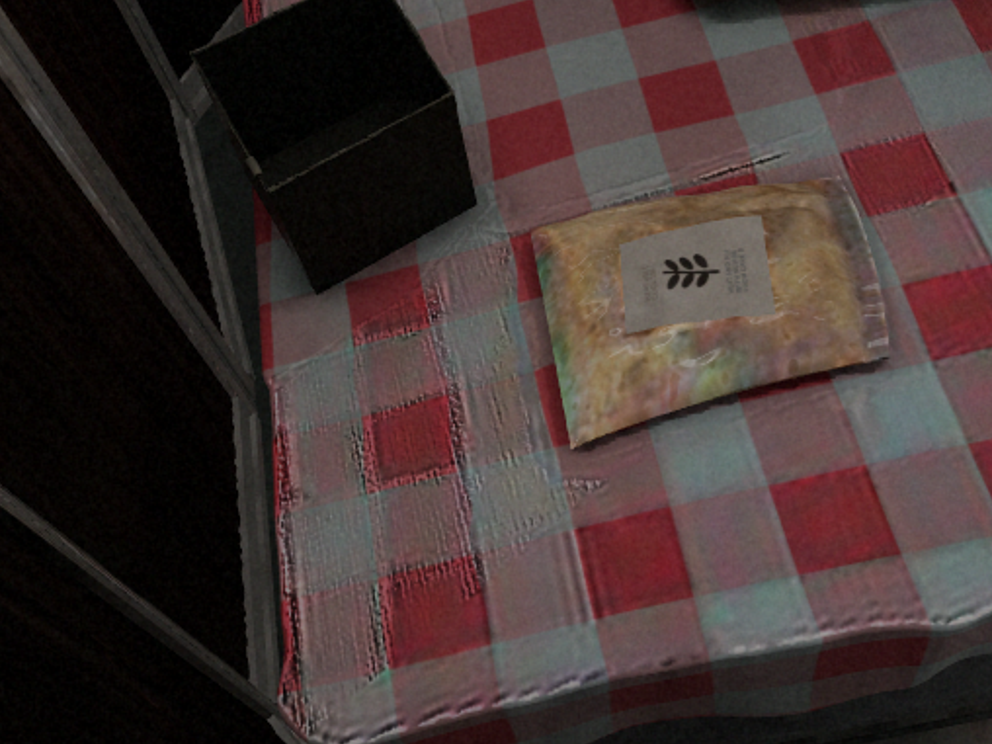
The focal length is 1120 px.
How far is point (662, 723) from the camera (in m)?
1.045
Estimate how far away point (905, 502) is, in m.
0.454
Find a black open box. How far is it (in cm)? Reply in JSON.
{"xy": [329, 166], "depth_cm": 50.9}
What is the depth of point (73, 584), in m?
0.740
